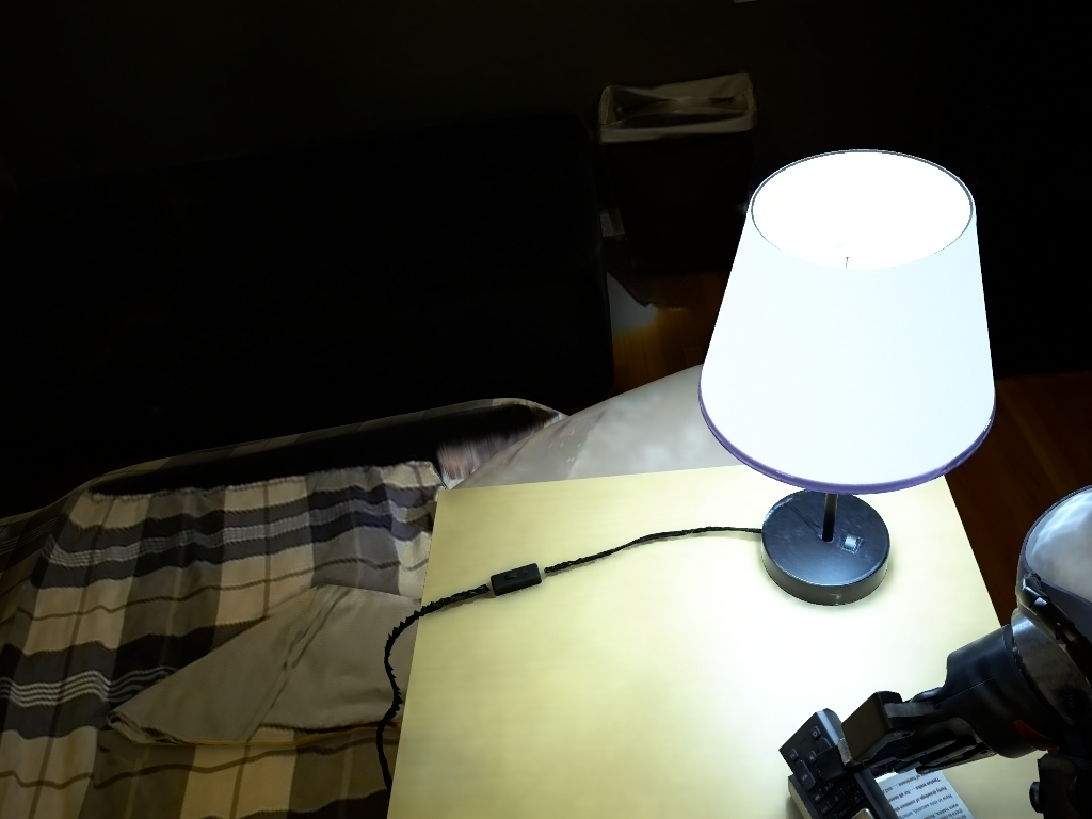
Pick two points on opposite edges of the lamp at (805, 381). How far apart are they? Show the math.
True size: about 21.3 cm
Edge pixels: (698, 393), (991, 361)
Size in pixels = sqrt((991 - 698)^2 + (393 - 361)^2) = 295 px
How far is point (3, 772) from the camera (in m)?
1.357
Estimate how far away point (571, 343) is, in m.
2.246
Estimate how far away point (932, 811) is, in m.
0.700
